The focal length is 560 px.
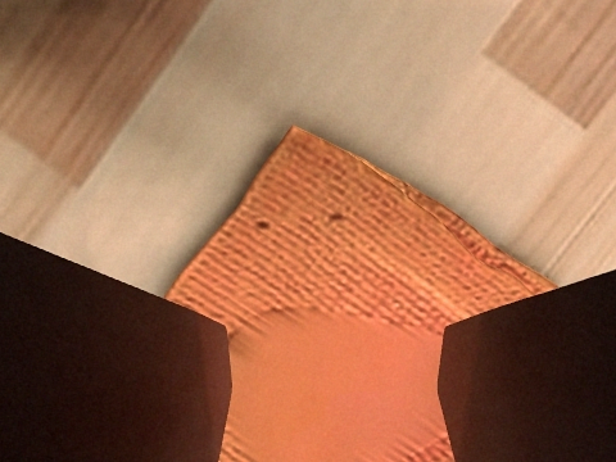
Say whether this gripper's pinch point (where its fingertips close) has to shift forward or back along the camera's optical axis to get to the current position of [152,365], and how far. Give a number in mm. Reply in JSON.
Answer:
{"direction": "back", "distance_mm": 34}

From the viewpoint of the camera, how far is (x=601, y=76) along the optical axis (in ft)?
0.430

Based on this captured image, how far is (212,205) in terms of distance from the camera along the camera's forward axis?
0.140m

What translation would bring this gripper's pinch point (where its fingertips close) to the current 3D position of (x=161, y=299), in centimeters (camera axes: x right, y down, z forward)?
(-1.6, -1.2, -3.2)

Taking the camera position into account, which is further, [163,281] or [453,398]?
[163,281]

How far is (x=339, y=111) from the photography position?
5.36 inches

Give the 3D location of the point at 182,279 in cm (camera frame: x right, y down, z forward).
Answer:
(-2.9, 1.1, 13.3)

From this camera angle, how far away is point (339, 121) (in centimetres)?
13.6

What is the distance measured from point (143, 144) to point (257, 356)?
0.194 feet

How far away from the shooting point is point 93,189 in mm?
142

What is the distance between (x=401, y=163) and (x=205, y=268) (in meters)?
0.053

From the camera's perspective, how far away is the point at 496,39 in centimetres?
13.2

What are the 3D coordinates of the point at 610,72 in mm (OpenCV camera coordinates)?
(71, -37, 131)

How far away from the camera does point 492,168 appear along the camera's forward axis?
0.134m

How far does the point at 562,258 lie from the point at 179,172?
9.6cm

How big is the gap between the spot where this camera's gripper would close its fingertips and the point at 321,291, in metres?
0.052

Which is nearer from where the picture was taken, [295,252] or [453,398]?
[453,398]

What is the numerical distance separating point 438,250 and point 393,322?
2.0 centimetres

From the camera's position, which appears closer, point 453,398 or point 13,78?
point 453,398

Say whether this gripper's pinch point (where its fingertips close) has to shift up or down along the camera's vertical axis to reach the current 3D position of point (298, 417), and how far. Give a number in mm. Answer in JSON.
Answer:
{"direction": "down", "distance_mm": 27}

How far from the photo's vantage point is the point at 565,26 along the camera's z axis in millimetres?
131

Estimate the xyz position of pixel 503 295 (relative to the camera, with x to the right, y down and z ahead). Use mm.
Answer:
(45, 15, 128)

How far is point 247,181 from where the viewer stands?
0.139 m

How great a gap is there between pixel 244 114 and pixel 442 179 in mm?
51

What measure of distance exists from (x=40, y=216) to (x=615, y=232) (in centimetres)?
14.2
